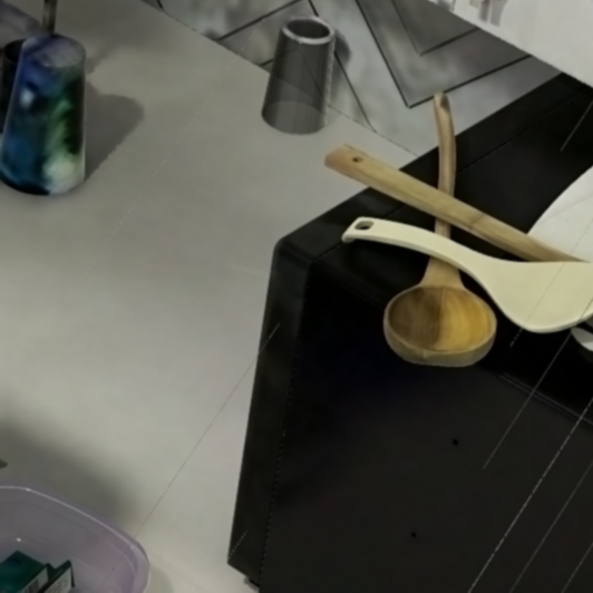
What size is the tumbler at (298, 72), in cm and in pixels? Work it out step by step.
Real size ≈ 12.3 cm
Edge pixels: (291, 133), (306, 14)
Size in pixels = √((306 - 291)² + (133 - 14)²) = 120 px
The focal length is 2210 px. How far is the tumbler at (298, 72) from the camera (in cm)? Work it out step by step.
Depth = focal length × real size / size in pixels = 2210 × 12.3 / 120 = 226.5 cm
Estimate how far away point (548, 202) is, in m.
1.635
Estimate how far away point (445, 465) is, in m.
1.512
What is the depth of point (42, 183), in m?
2.079
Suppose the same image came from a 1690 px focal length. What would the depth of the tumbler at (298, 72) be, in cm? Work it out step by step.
Depth = focal length × real size / size in pixels = 1690 × 12.3 / 120 = 173.2 cm
